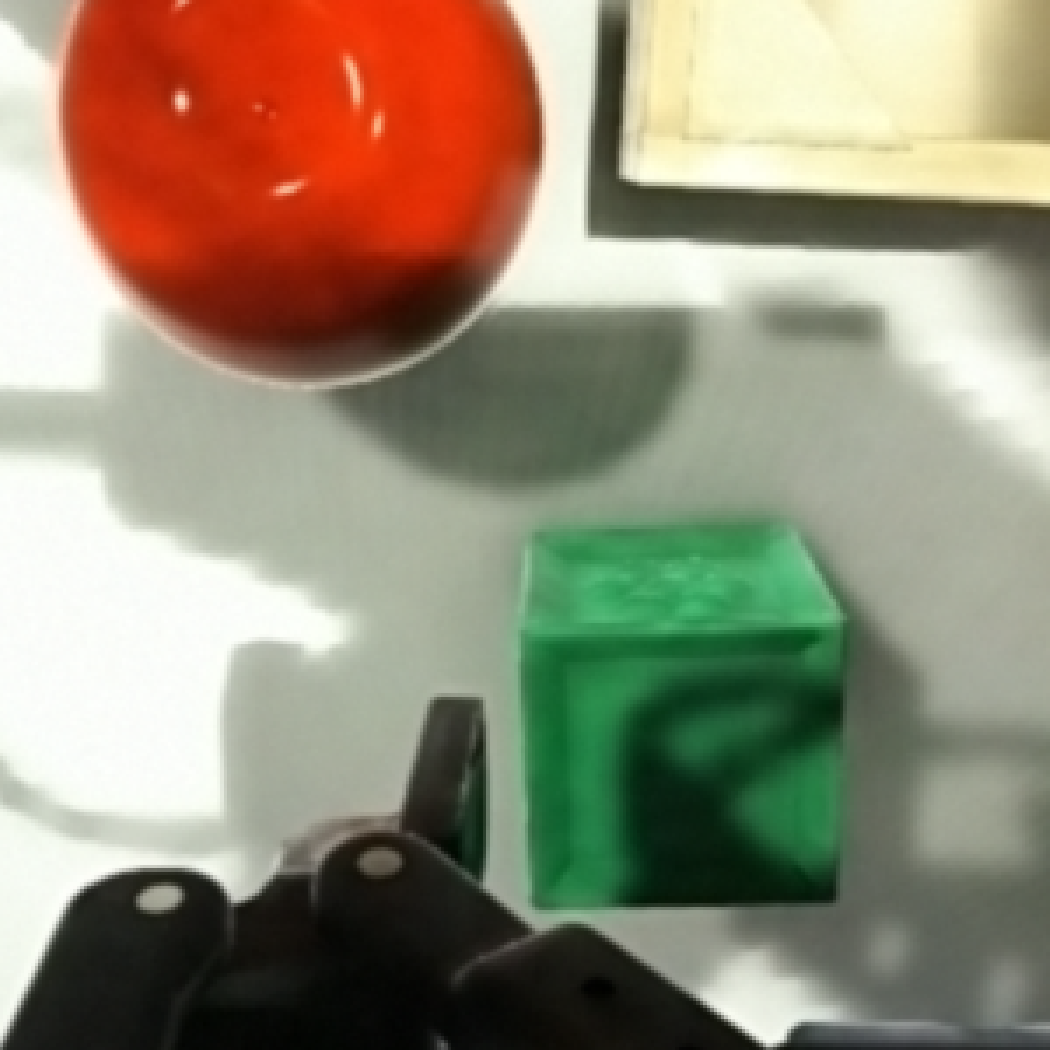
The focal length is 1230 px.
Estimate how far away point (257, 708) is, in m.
0.267
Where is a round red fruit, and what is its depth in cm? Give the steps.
Location: (344, 138)
Edges: (60, 127), (542, 127)
Span in the image = 542 - 60 = 482 px
True span ~ 6.8 cm
Distance = focal length * true span / span in the image = 1230 * 6.8 / 482 = 17.4 cm
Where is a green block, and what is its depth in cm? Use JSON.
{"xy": [624, 799], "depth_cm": 21.3}
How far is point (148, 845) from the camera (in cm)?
27.5
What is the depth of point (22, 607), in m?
0.262
